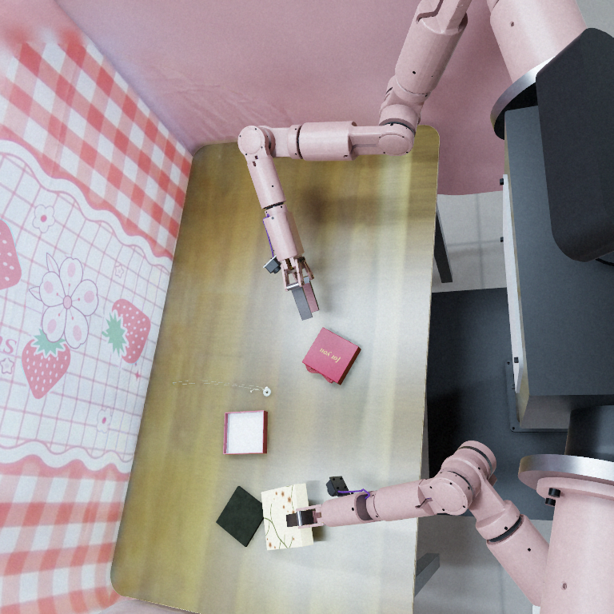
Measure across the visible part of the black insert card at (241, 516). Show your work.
Actual size ≈ 8.2 cm
Endpoints: (231, 534), (254, 496)
Apparent size = √((254 − 231)² + (534 − 496)²) = 44 px
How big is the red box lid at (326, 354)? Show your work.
Actual size ≈ 8.9 cm
Endpoints: (311, 346), (350, 368)
Apparent size = √((350 − 311)² + (368 − 346)²) = 45 px
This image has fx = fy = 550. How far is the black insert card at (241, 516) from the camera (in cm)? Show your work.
Distance from the camera = focal length × actual size / apparent size = 550 × 8.2 / 44 = 102.5 cm
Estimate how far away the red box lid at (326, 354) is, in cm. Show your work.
Distance from the camera = focal length × actual size / apparent size = 550 × 8.9 / 45 = 108.8 cm
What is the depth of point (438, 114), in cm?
116.7
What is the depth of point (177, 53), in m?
1.08
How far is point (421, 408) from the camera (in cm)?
101.6
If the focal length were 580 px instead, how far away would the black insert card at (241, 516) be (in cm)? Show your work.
Distance from the camera = focal length × actual size / apparent size = 580 × 8.2 / 44 = 108.1 cm
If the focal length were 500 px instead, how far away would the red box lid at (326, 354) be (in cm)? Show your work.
Distance from the camera = focal length × actual size / apparent size = 500 × 8.9 / 45 = 98.9 cm
